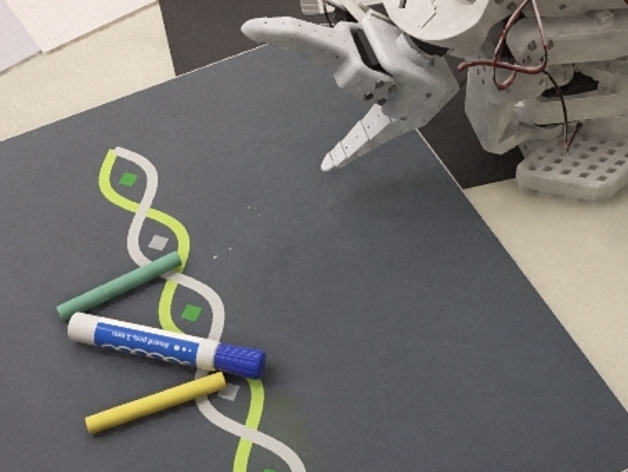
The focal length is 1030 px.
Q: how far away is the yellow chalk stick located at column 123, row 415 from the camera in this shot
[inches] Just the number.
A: 22.5
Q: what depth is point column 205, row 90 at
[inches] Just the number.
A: 28.9
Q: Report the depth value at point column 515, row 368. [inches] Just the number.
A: 23.1
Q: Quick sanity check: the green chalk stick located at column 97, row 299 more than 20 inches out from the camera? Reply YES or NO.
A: YES
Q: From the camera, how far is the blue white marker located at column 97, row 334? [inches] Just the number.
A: 23.5
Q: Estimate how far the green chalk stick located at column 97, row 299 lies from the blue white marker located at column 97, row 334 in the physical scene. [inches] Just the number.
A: 1.2
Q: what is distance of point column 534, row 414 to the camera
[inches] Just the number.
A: 22.4
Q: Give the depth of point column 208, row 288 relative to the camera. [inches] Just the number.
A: 24.8
